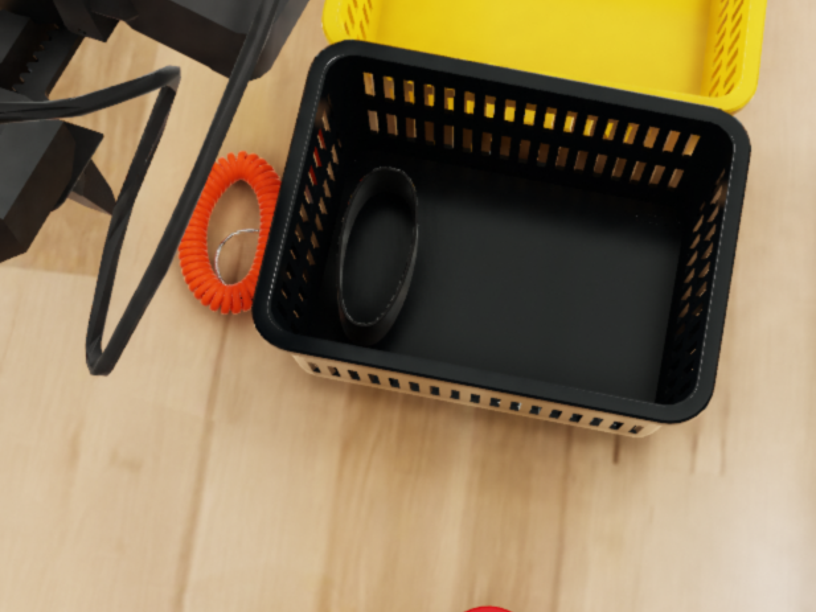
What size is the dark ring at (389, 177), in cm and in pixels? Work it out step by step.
True size: about 6.4 cm
Edge pixels: (363, 344), (388, 167)
Size in the image = sqrt((388 - 363)^2 + (344 - 167)^2) = 179 px
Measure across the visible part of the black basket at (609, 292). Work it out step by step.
True size: about 15.2 cm
Edge pixels: (277, 196), (731, 282)
Size in the image = sqrt((731 - 277)^2 + (282 - 196)^2) = 462 px
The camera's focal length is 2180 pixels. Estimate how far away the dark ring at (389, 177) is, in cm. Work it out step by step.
Distance from the camera = focal length * true size / size in the image = 2180 * 6.4 / 179 = 77.9 cm
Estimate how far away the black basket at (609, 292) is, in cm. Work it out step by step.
Distance from the camera = focal length * true size / size in the image = 2180 * 15.2 / 462 = 71.7 cm
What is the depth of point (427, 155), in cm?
79.2
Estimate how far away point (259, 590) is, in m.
0.731
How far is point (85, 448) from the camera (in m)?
0.748
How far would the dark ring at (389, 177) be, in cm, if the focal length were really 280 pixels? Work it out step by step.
Distance from the camera = focal length * true size / size in the image = 280 * 6.4 / 179 = 10.0 cm
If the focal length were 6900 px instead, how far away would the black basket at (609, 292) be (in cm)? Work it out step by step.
Distance from the camera = focal length * true size / size in the image = 6900 * 15.2 / 462 = 227.0 cm
